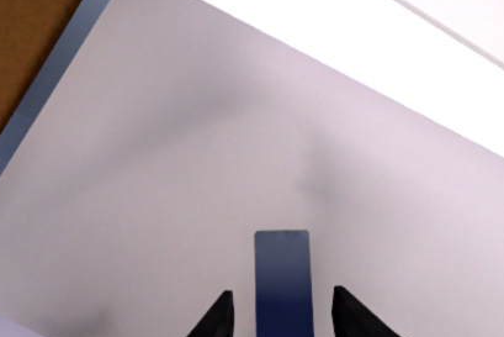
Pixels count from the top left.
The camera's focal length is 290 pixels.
[INFO] depth of the blue rectangular slab at column 287, row 259: 12 cm
